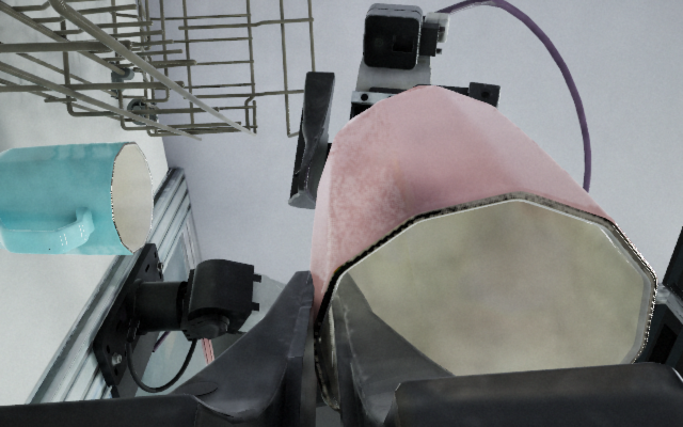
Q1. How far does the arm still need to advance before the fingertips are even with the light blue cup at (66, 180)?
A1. 16.5 centimetres

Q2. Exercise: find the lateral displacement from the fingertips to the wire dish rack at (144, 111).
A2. Left: 14.5 centimetres

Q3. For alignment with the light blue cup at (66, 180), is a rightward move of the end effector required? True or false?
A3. False

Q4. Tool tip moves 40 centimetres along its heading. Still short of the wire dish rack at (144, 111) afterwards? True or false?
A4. False

